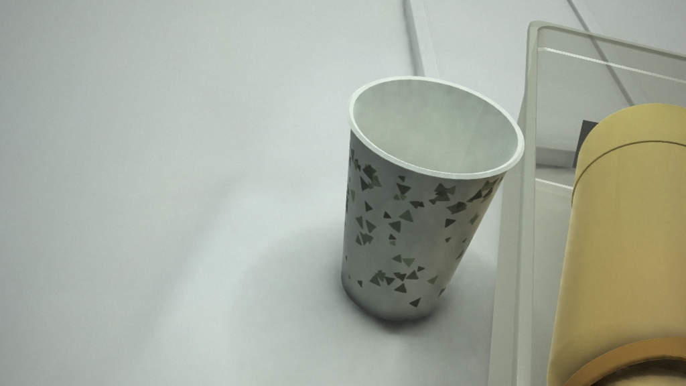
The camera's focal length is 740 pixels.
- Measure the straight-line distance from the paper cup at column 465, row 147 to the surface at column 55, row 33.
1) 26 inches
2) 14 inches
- 2
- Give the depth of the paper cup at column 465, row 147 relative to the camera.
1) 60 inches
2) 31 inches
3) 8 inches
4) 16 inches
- 4
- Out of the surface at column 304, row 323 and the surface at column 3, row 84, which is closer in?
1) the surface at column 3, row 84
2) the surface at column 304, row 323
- 2
